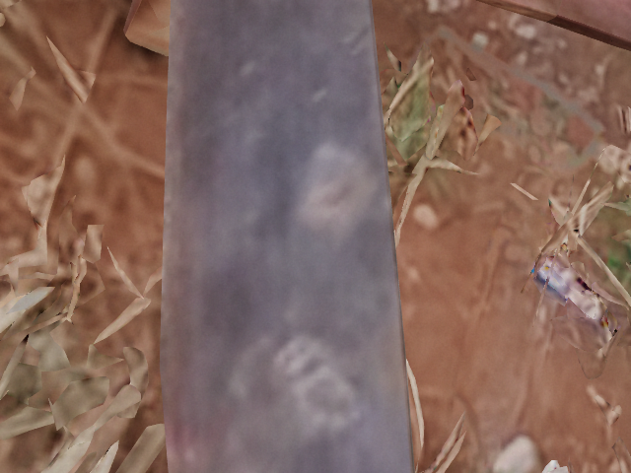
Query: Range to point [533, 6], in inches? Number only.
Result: 11.2
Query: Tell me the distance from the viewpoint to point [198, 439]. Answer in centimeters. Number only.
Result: 9.8
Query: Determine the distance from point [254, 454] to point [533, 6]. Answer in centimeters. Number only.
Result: 24.6
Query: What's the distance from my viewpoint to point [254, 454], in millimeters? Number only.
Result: 96
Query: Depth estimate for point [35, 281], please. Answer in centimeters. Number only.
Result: 25.1
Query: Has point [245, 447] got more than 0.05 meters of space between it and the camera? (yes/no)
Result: Yes.
